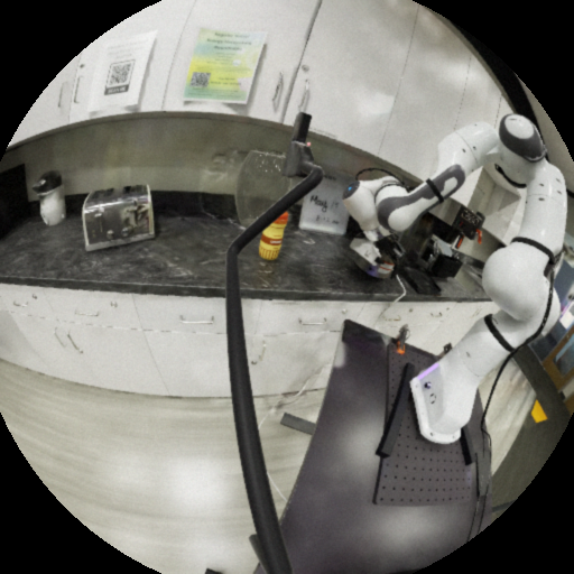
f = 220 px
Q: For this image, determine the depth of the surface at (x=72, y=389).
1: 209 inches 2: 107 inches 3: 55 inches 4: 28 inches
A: 4
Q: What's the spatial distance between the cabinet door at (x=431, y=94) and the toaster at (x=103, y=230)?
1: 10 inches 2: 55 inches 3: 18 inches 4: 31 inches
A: 2
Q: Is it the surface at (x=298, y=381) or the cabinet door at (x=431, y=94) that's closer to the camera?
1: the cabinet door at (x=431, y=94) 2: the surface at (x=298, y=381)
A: 1
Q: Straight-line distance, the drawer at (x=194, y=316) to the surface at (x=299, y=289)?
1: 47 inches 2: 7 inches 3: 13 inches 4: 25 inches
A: 3
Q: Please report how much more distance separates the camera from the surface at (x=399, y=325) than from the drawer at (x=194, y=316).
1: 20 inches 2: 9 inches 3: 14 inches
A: 3
